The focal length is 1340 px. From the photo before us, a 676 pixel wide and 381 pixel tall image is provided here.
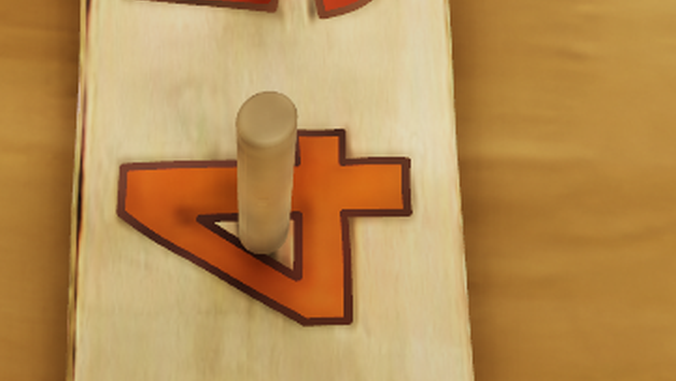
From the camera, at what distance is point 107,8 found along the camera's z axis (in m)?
0.197

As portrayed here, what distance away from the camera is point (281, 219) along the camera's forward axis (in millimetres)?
174

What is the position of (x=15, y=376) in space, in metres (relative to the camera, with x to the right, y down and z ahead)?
(-0.046, 0.027, 0.191)

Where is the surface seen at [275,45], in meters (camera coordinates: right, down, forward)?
(-0.009, -0.021, 0.195)

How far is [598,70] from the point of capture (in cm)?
20.9

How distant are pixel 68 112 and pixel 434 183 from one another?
0.190ft

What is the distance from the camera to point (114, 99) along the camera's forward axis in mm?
192

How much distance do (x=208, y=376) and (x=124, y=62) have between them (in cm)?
4.8

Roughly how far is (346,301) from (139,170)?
0.035 m

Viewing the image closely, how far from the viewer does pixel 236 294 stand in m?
0.183

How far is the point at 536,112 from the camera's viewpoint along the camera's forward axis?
0.676ft

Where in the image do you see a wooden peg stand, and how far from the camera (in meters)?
[322,327], 0.182 meters

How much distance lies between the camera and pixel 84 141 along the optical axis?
190 mm

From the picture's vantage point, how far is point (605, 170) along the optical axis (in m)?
0.203

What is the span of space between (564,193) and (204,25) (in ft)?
0.195
